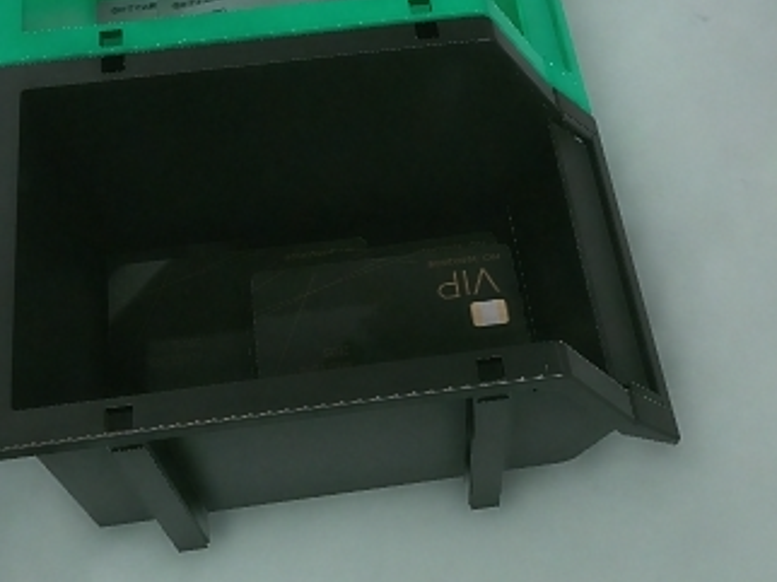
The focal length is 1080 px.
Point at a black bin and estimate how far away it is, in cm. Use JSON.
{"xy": [517, 167], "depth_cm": 36.1}
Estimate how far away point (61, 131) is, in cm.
31.4
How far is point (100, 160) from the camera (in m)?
0.327
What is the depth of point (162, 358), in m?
0.341
